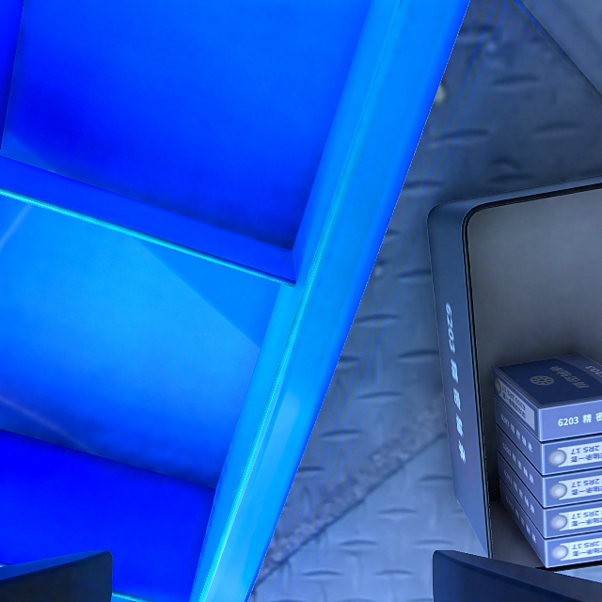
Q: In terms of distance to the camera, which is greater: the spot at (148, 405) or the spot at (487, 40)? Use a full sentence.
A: Given the spot at (148, 405) and the spot at (487, 40), the farther one from the lens is the spot at (148, 405).
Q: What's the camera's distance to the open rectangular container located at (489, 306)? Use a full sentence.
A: The estimated depth of the open rectangular container located at (489, 306) from the camera is 214 mm.
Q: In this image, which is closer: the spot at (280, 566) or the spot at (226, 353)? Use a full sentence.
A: Of the spot at (280, 566) and the spot at (226, 353), the lower depth value goes to the spot at (226, 353).
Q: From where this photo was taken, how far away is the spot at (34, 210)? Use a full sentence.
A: The depth of the spot at (34, 210) is 200 mm.
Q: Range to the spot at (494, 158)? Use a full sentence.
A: Seen from the camera, the spot at (494, 158) lies at a depth of 200 mm.
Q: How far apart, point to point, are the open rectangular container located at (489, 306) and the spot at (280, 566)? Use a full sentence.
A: A string stretched from the open rectangular container located at (489, 306) to the spot at (280, 566) would measure 192 mm.
